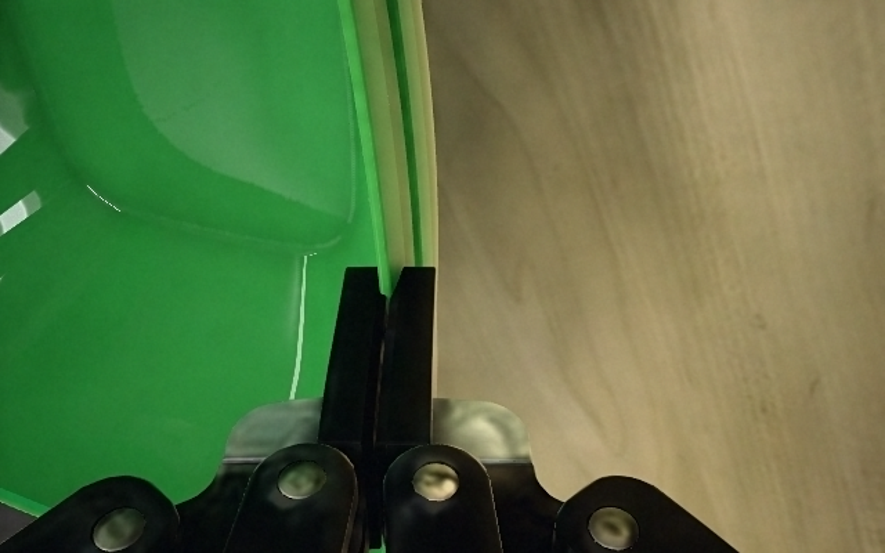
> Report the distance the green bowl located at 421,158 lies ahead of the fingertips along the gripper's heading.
0.5 in.
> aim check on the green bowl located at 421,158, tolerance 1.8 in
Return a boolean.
True
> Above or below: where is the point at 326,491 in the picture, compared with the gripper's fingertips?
Below.
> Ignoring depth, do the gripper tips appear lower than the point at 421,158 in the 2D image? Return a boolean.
True.
